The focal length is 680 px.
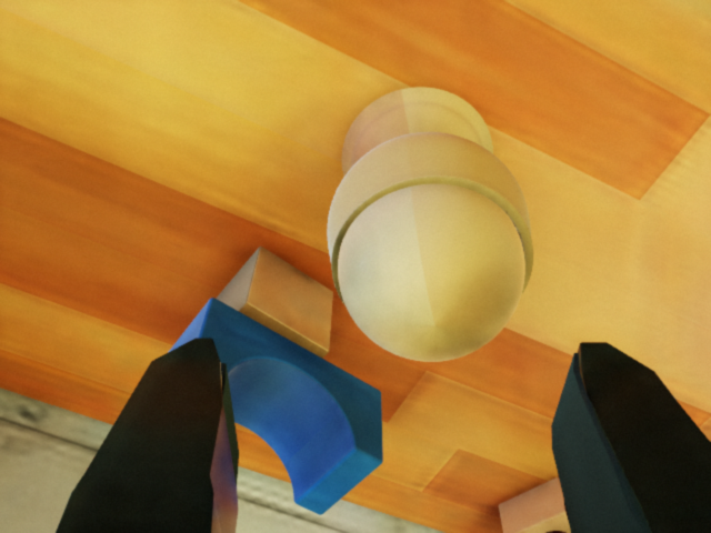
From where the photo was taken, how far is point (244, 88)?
0.187 metres

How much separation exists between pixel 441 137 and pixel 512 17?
1.89 inches

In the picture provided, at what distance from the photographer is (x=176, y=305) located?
0.753 ft

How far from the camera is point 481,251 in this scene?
0.131 metres

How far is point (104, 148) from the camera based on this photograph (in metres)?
0.198

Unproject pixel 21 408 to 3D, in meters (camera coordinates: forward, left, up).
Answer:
(0.250, 0.123, -0.052)

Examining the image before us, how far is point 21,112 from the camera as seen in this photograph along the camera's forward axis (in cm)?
19.2

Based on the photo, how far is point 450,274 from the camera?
130mm

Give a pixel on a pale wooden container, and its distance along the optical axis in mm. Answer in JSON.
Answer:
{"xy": [456, 148], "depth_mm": 148}

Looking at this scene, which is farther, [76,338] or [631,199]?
[76,338]

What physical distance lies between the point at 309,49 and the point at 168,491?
0.129m

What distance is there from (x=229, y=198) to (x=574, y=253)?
110 mm

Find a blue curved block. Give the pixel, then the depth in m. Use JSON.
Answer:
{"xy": [347, 413], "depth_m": 0.189}

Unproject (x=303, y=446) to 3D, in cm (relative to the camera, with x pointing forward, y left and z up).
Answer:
(19.7, 1.5, -5.2)

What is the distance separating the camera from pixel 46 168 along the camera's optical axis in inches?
7.93

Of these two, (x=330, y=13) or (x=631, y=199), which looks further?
(x=631, y=199)

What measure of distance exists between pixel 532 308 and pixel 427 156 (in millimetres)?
101

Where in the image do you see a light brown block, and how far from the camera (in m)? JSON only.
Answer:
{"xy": [293, 295], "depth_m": 0.207}

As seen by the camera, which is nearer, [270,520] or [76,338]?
[76,338]

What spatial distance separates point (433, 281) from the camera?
130 mm
